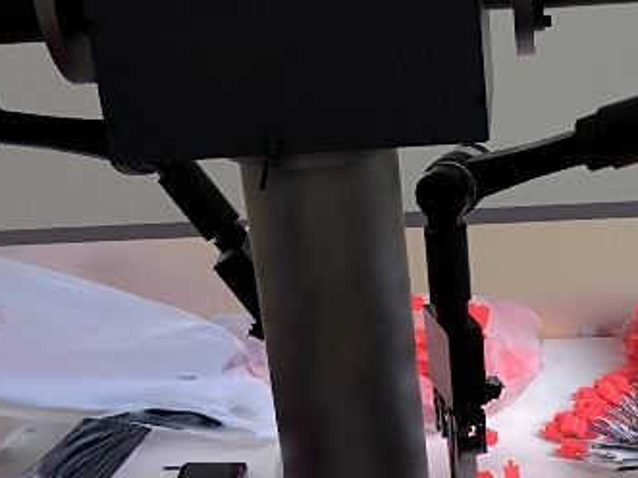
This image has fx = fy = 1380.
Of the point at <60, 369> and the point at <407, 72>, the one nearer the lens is the point at <407, 72>.
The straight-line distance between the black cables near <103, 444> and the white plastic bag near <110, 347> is 0.6 feet.
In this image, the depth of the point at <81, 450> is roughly 5.9 feet.
